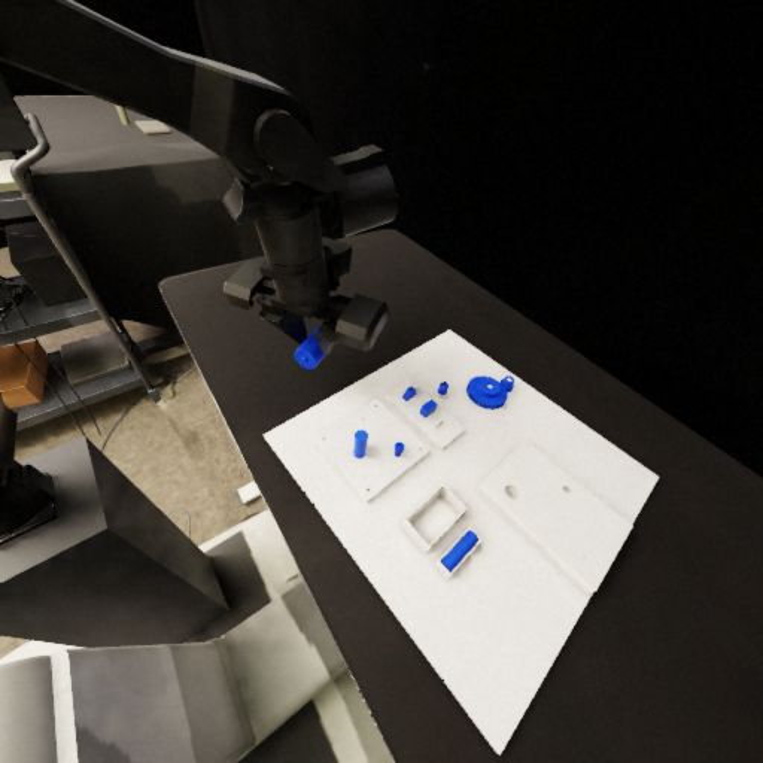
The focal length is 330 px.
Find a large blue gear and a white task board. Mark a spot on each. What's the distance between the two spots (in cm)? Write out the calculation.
Large blue gear: pixel (488, 395), depth ≈ 50.9 cm
White task board: pixel (483, 640), depth ≈ 31.8 cm
Gap across the image ≈ 23.4 cm
Depth gap = 50.9 − 31.8 = 19.1 cm
Total distance = √(gap across the image² + depth gap²) = √(23.4² + 19.1²) = 30.2 cm
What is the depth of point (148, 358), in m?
1.642
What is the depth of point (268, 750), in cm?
62.8
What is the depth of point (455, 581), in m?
0.349
